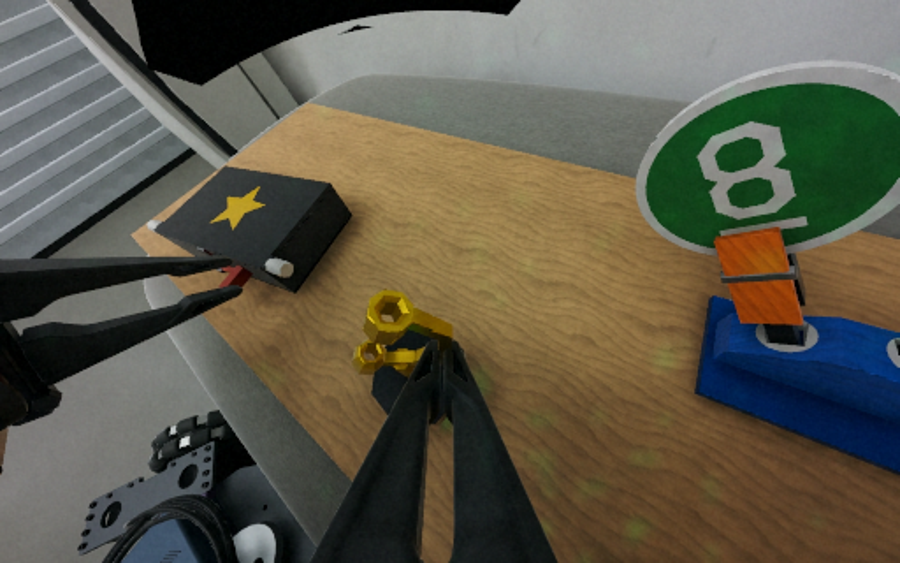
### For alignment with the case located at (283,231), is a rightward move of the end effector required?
no

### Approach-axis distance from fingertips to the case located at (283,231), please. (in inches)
4.5

